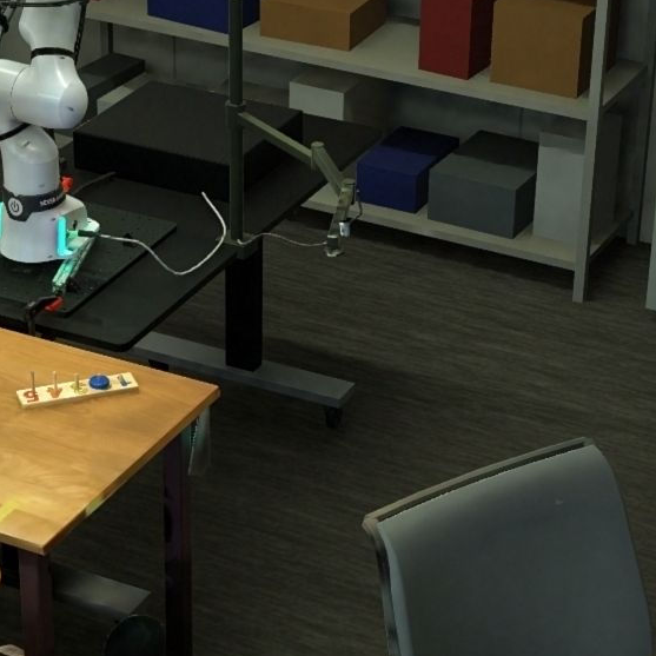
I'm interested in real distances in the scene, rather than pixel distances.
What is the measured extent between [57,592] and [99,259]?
715 mm

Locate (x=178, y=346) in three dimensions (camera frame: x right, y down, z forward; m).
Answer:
(-0.378, 0.048, 5.543)

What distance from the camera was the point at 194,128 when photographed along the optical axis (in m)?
4.859

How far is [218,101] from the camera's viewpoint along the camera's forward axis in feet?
16.405

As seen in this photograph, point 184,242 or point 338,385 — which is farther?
point 338,385

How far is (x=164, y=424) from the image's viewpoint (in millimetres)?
3912

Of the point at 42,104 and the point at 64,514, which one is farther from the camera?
the point at 42,104

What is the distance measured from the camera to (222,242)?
453.6 cm

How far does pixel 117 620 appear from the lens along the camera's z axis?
4547 mm

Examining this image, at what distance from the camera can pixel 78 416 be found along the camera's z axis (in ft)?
12.898

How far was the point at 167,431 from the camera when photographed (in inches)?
153.18

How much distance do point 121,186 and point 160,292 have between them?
1.702 feet

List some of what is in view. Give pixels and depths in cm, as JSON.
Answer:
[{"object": "wooden peg holder", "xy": [35, 402], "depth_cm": 394.9}]

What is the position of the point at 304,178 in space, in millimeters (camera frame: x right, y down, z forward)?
(-52, -331, 4862)

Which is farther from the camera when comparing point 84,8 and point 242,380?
point 242,380

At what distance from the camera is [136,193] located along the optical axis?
4.773 metres

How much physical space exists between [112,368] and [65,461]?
0.338 m

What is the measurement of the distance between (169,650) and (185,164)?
1.088 m
